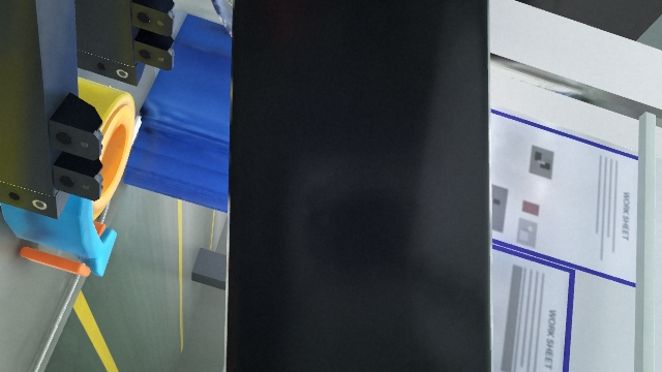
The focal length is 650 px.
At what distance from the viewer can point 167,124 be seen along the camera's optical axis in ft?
2.45

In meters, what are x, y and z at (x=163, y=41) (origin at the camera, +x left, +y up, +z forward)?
(0.092, 0.079, 0.358)

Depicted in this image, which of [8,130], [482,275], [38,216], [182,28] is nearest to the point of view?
[482,275]

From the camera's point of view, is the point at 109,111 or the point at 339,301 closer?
the point at 339,301

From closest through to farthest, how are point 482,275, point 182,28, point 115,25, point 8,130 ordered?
point 482,275 → point 8,130 → point 115,25 → point 182,28

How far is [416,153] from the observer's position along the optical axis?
7.3 cm

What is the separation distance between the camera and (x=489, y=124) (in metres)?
0.07

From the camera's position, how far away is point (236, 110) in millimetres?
74

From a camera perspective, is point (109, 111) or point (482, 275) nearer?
point (482, 275)

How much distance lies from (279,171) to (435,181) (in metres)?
0.02

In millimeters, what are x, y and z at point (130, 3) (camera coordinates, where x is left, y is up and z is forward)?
(102, 93, 330)

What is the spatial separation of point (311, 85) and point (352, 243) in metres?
0.02

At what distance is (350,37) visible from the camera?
0.07m

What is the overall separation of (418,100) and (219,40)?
0.77m

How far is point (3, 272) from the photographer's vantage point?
0.49 metres

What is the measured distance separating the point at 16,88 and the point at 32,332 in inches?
16.18

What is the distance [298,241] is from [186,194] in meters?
0.71

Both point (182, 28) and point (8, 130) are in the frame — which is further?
point (182, 28)

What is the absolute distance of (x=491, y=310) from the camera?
0.07 meters

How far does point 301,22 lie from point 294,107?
10 millimetres

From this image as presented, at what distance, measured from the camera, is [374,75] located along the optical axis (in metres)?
0.07

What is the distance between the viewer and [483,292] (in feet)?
0.23

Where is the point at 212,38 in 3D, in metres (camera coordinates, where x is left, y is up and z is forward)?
(0.146, 0.182, 0.803)
